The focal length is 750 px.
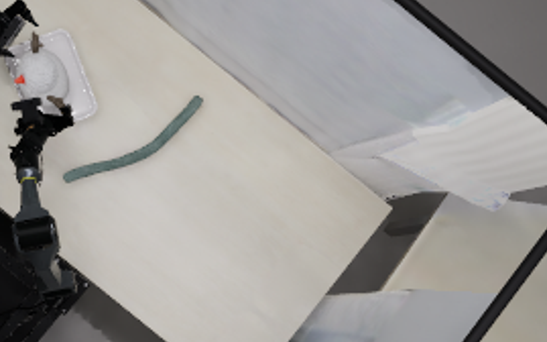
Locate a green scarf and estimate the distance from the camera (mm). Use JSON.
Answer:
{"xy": [192, 108], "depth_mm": 2162}

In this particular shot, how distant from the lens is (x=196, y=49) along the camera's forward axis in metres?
2.209

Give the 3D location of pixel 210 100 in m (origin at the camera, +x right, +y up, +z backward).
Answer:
(-0.184, 0.201, -2.198)

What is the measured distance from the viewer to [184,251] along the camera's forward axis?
2125 mm

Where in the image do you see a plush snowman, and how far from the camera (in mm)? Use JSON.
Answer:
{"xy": [39, 80], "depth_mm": 1923}

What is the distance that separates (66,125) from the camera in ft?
6.269

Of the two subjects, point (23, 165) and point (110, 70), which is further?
point (110, 70)

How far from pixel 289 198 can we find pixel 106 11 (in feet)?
2.467

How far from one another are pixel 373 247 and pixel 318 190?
855mm

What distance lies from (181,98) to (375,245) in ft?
3.817

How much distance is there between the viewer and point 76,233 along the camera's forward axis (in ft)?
6.798

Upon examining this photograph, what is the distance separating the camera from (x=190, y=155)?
216.5 centimetres

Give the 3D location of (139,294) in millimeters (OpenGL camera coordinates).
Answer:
(-377, -346, -2084)

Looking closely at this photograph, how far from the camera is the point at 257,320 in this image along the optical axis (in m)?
2.140

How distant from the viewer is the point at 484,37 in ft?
10.510

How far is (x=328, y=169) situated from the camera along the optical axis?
223.8 cm

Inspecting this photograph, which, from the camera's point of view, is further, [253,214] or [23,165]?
[253,214]

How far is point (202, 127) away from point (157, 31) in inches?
11.98
